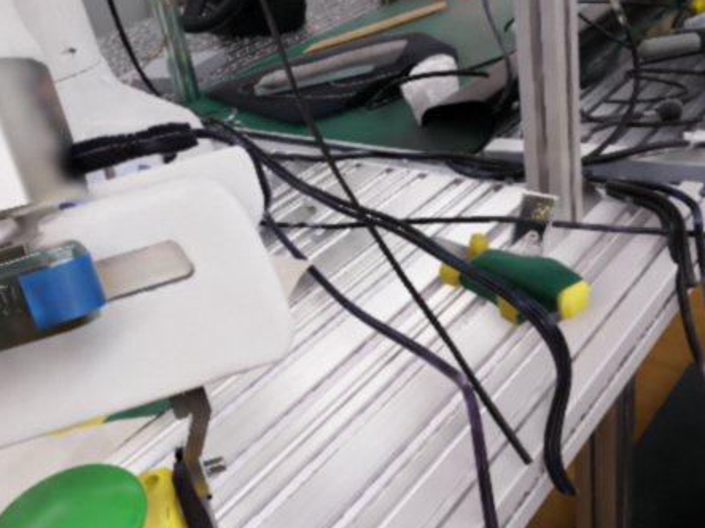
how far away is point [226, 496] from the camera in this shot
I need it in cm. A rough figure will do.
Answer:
38
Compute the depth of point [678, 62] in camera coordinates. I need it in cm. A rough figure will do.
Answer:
93
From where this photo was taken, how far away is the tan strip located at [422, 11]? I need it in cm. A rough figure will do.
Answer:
139
